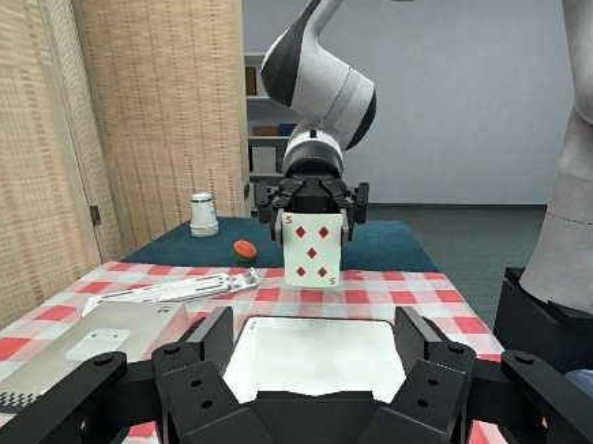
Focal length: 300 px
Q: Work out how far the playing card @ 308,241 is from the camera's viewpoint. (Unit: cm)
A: 29 centimeters or so.
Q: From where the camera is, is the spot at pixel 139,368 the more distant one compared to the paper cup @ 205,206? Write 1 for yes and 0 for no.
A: 0
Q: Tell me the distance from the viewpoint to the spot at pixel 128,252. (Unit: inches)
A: Its depth is about 45 inches.
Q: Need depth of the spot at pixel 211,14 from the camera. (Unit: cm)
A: Looks like 92 centimeters.
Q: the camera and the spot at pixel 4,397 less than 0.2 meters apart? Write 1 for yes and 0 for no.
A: 0
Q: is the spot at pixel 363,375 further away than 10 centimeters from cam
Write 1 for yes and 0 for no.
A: 1
